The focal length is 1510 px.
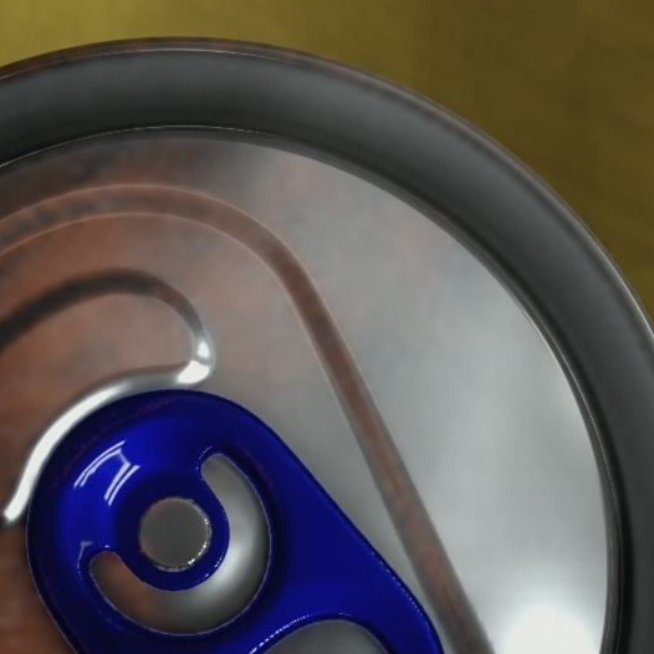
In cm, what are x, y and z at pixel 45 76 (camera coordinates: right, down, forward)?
(-1.5, -1.3, 8.0)

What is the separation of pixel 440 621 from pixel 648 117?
0.141 m

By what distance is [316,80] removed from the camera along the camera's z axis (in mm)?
81

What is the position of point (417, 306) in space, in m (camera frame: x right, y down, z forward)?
(0.005, -0.001, 0.081)

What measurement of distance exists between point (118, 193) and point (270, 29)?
0.128 m

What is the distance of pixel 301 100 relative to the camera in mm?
83

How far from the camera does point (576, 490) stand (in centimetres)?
7.9

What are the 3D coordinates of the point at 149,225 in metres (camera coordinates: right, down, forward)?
(-0.010, -0.006, 0.082)

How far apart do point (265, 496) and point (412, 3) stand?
0.468ft

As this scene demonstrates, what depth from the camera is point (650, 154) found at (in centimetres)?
20.4

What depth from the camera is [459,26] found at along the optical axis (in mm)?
207

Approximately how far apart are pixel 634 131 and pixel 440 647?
0.462 feet

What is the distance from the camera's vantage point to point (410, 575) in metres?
0.077

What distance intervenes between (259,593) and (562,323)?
0.074ft

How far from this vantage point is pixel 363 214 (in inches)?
3.25

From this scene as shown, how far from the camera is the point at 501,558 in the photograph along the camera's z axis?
78 millimetres

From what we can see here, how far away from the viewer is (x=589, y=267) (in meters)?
0.079
